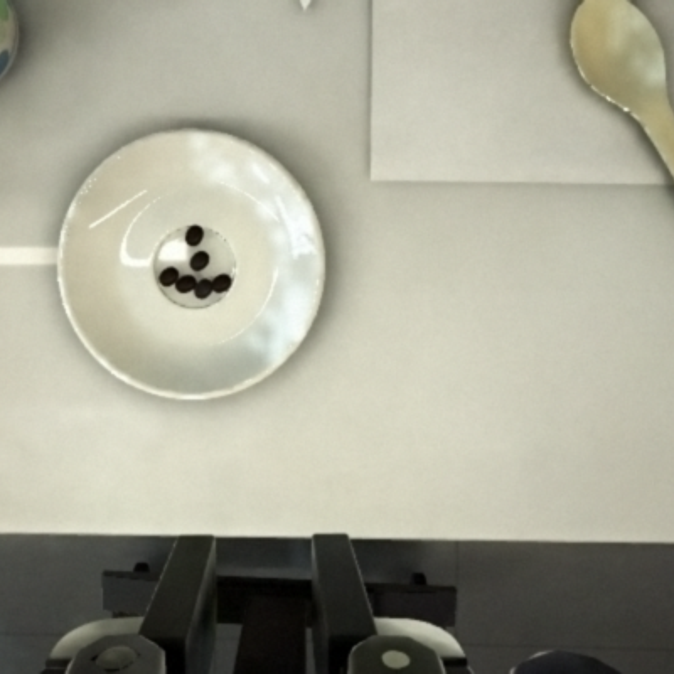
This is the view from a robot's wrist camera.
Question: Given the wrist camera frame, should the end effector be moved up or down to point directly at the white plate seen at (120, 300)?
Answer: Needs to go up.

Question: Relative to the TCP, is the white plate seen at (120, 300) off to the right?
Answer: no

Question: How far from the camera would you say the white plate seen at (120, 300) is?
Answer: I'd say 11.1 inches.

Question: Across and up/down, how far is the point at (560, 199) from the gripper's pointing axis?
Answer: It's 5.2 inches right and 3.9 inches up in the gripper's frame.

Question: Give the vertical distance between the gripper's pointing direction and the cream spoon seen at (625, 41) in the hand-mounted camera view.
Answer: Around 6.6 inches up, I think.

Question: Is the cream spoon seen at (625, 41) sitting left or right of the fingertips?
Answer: Right.

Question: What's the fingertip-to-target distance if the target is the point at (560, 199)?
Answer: Looks like 9.2 inches.

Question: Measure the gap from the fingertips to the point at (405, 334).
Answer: I'd put it at 7.2 inches.

